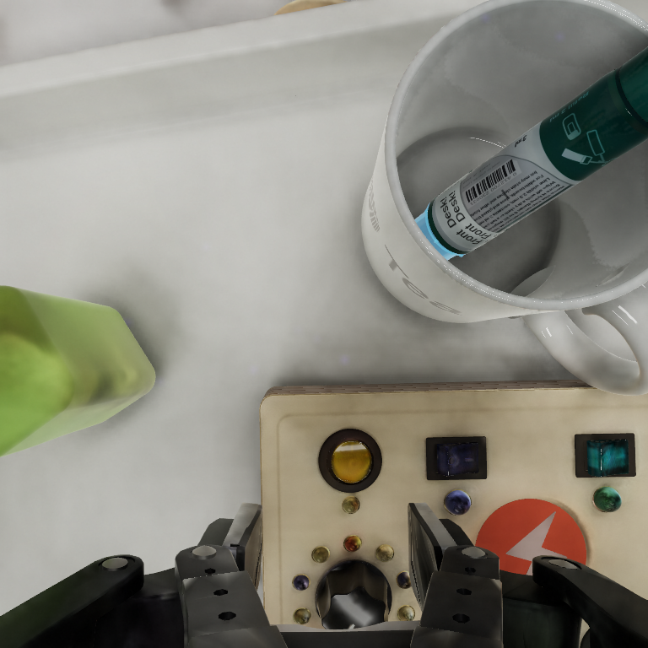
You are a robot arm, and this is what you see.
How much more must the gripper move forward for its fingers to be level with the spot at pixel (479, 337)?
6 centimeters
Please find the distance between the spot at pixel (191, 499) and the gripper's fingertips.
9 centimeters
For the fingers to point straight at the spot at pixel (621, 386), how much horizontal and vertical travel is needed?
Right: 9 centimeters, up: 4 centimeters
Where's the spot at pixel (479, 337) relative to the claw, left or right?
Right
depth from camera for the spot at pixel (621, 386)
18 centimeters
